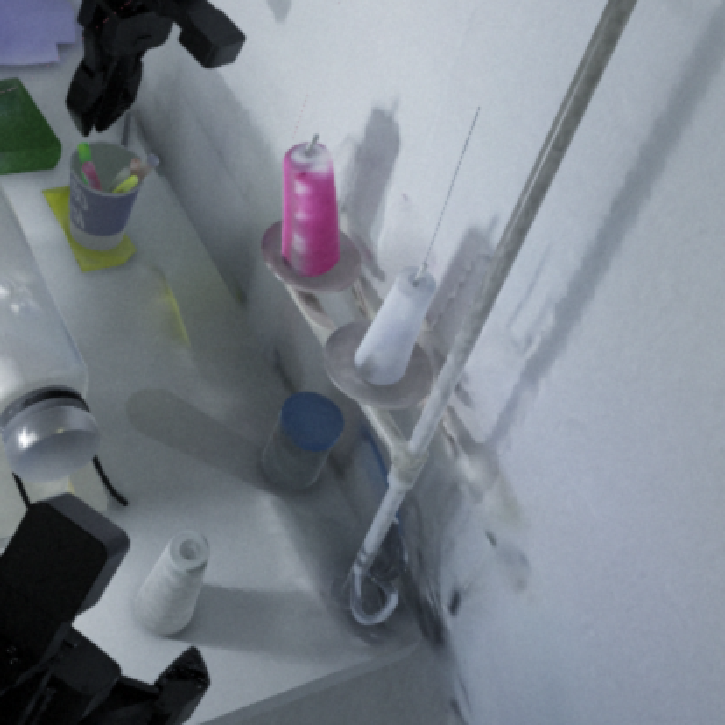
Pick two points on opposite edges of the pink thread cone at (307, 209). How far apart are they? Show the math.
Physical size ≈ 4.7 cm
Edge pixels: (284, 209), (337, 209)
Size in the image = 337 - 284 = 53 px
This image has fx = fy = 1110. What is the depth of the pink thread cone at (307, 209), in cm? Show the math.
Depth = focal length × physical size / size in the image = 1110 × 4.7 / 53 = 98.4 cm
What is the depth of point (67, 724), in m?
0.586
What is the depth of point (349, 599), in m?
1.068
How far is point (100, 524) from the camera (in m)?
0.533
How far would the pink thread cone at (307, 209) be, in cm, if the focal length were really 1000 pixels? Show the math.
Depth = focal length × physical size / size in the image = 1000 × 4.7 / 53 = 88.7 cm
